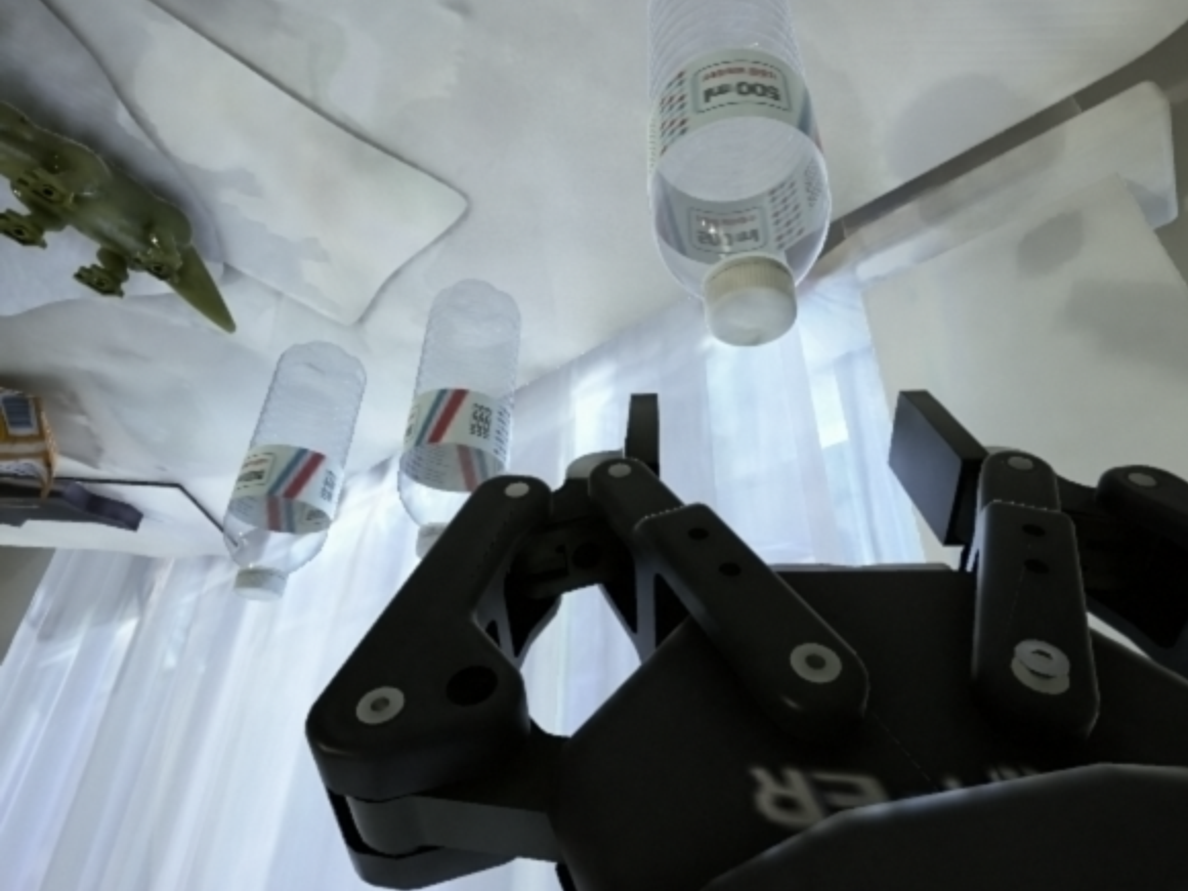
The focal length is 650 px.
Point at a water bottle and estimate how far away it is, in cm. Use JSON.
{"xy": [726, 95], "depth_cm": 21.3}
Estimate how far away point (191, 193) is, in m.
0.380
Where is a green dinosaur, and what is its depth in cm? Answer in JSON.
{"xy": [87, 195], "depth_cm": 33.9}
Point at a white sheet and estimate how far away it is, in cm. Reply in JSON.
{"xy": [220, 130], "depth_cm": 34.8}
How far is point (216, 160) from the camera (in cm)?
36.4
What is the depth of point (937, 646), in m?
0.082
